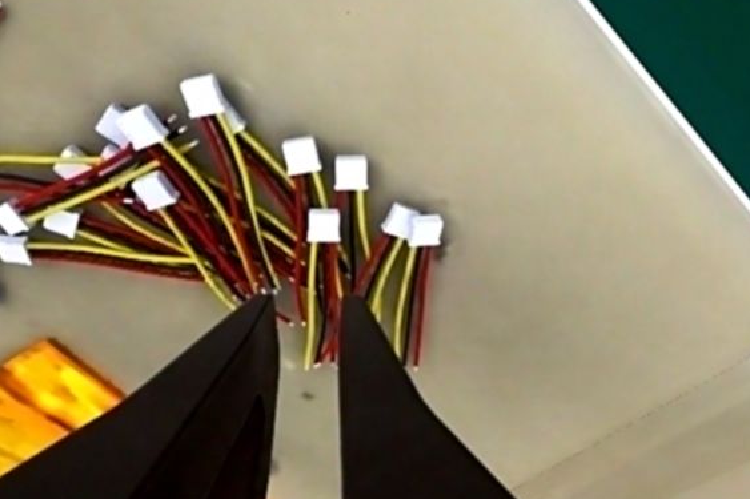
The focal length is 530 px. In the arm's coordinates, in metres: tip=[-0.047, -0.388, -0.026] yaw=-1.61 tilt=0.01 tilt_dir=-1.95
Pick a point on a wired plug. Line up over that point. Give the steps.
Wired plug: pixel (321, 217)
Going straight down, the gripper lands at: (321, 222)
Gap right in the picture ≈ 0.000 m
Gap up in the picture ≈ 0.001 m
Picture right, in the arm's axes = (cos(yaw), sin(yaw)) = (cos(-1.61), sin(-1.61)) = (-0.039, -0.999)
Picture up, in the arm's axes = (-sin(yaw), cos(yaw)) = (0.999, -0.039)
Move = gap right * picture right + gap up * picture up = 0.000 * (-0.039, -0.999) + 0.001 * (0.999, -0.039) = (0.001, 0.000) m
New position = tip + move = (-0.047, -0.388) + (0.001, 0.000) = (-0.046, -0.388) m
Distance to move = sqrt(0.001^2 + 0.000^2) = 0.001 m
Lined up before the move (within 0.02 m)? 0.001 < 0.02, so yes
